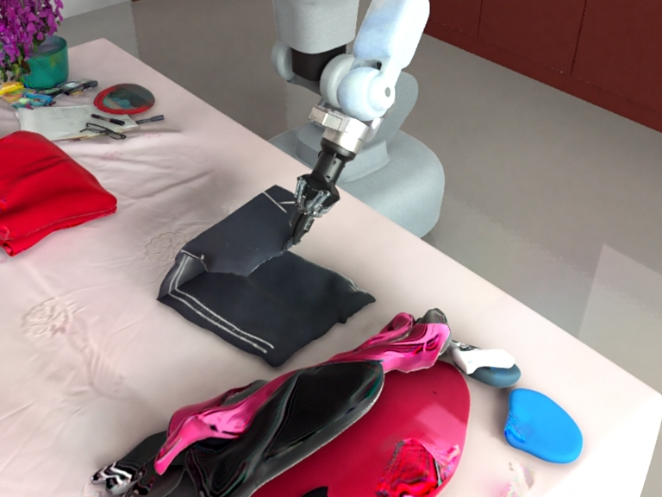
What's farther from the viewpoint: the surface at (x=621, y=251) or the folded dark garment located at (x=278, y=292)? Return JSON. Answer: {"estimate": "surface at (x=621, y=251)"}
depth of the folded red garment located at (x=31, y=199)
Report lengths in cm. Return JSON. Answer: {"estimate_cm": 174}
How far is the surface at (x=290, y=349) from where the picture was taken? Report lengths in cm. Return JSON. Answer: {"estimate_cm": 147}
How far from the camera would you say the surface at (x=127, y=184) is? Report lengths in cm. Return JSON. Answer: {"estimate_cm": 193}
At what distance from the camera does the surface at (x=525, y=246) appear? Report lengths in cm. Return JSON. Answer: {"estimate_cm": 257}
